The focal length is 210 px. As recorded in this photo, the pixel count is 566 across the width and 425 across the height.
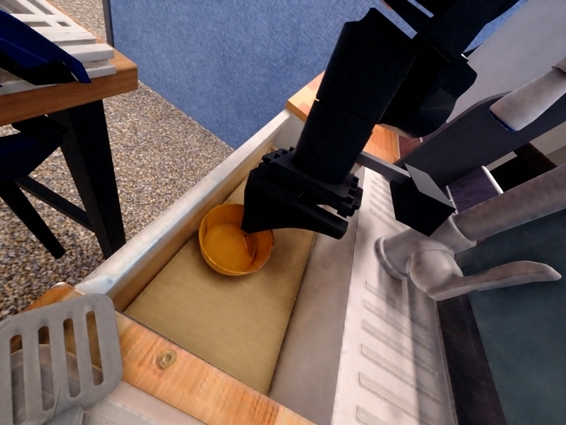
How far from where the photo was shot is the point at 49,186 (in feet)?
1.83

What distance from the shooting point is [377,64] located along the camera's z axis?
0.433 ft

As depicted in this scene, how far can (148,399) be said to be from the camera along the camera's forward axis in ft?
0.28

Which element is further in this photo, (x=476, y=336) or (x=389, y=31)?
(x=476, y=336)

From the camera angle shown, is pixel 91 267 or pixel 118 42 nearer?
pixel 91 267

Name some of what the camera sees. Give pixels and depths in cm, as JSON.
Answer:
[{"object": "tap lever", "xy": [426, 275], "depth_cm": 16.7}, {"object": "orange container", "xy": [242, 253], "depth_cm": 24.6}, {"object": "tap spout", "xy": [539, 189], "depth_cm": 13.8}]

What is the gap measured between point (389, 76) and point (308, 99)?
0.25 metres

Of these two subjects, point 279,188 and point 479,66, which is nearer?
point 279,188

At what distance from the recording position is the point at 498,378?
134 mm

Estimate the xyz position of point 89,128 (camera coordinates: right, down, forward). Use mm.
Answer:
(-215, -93, 229)

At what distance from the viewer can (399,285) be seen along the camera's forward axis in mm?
213

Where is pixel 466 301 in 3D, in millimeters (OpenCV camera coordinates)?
(180, 87, 201)

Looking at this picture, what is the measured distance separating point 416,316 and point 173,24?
1.02 meters

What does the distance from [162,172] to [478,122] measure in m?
0.83

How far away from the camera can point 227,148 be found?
38.34 inches

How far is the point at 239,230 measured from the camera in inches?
10.20

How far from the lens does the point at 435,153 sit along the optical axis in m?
0.29

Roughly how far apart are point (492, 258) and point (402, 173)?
10.9cm
